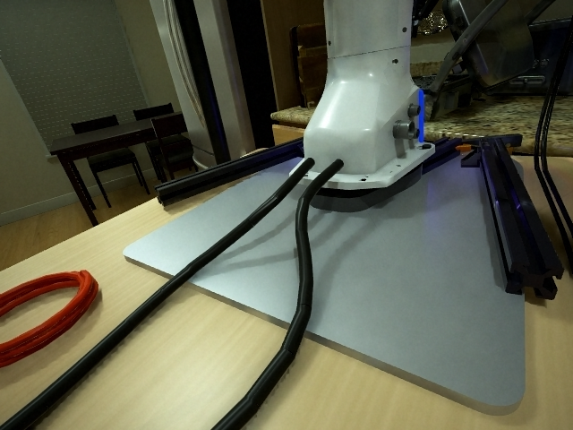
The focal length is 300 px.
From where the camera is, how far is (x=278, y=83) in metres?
1.348

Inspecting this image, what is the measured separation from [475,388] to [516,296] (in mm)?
91

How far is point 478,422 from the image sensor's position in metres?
0.164

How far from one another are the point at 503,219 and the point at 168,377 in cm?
29.9

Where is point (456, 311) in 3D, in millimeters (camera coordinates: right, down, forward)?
(123, 70, 221)

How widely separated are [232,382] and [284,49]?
138.1cm

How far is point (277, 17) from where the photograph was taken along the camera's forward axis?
1254mm

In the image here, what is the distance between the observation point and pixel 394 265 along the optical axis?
0.907 ft

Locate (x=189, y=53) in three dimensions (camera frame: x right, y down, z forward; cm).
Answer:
(-17.6, -29.3, 55.1)

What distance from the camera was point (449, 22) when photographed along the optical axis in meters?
0.701

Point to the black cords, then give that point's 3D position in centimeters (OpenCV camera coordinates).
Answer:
(265, 387), at (-1.3, 10.6, 18.7)

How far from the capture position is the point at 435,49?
1309 mm

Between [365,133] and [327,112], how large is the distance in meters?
0.063

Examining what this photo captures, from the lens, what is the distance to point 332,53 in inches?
15.88

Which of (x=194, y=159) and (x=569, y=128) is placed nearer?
(x=569, y=128)

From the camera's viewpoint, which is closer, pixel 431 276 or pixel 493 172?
pixel 431 276

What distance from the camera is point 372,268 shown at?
0.909ft

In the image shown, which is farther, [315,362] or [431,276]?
[431,276]
